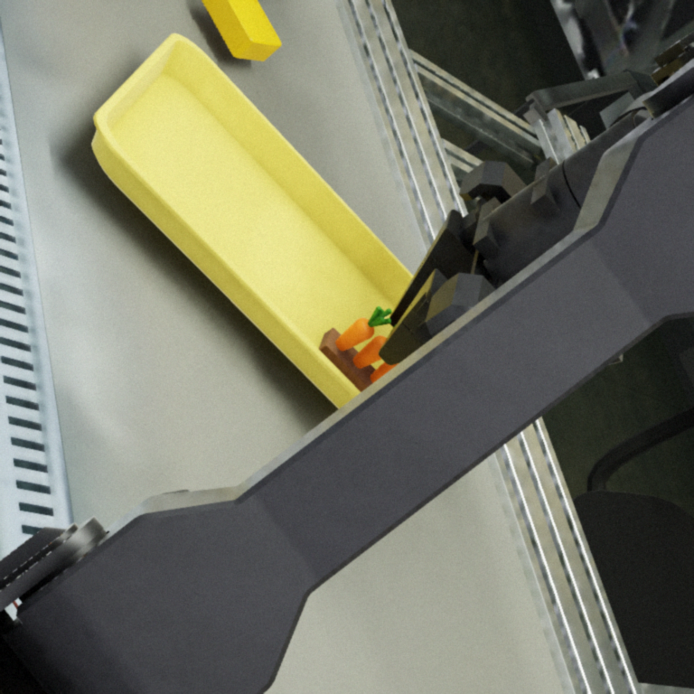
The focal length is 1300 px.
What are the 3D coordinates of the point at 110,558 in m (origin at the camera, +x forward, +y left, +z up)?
(0.401, 0.073, -0.065)

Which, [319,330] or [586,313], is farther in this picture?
[319,330]

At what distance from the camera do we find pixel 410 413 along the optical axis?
0.415 metres

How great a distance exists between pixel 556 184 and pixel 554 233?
0.087ft

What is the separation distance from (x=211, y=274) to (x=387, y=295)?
0.180 meters

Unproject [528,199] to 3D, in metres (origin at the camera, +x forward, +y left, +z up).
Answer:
(0.717, -0.100, 0.081)

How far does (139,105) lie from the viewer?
79.4 centimetres

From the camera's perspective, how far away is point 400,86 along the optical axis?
1.142 meters

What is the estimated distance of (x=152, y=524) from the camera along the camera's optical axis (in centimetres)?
40.5

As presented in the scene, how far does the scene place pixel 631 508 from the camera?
68.02 inches

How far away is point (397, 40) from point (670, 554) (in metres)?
0.868

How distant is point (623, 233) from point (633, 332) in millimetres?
32

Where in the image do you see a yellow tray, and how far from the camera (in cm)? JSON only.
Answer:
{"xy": [212, 169], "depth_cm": 81.8}

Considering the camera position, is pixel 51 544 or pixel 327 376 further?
pixel 327 376

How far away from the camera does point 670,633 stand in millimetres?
1625

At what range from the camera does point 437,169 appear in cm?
110.6

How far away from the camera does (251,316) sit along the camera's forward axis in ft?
2.496

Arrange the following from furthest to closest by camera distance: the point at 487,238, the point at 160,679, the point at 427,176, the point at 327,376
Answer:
the point at 427,176 → the point at 327,376 → the point at 487,238 → the point at 160,679
